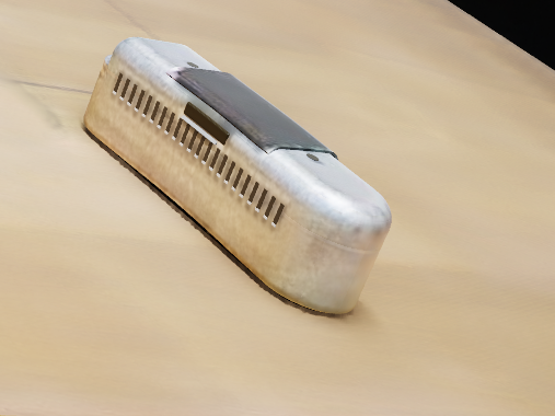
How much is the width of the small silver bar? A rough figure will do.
I'd put it at 0.03 meters.
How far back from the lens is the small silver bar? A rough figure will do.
Around 0.42 meters.
